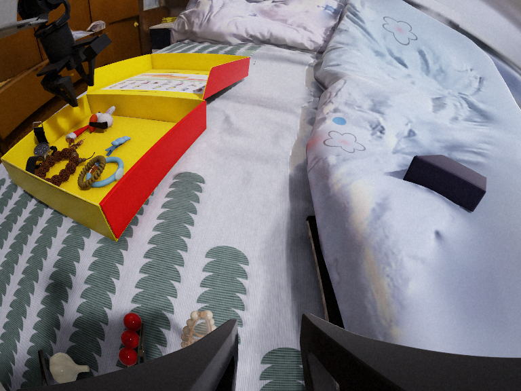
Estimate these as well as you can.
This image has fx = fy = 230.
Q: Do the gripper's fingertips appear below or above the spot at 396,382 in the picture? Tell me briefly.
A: In the picture, the gripper's fingertips are above the spot at 396,382.
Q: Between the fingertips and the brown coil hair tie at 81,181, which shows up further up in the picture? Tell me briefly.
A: In the picture, the brown coil hair tie at 81,181 appears further up.
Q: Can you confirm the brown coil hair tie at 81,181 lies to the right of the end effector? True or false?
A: False.
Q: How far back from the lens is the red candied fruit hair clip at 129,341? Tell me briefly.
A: Roughly 0.151m from the viewpoint.
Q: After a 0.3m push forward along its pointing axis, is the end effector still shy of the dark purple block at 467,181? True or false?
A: False.
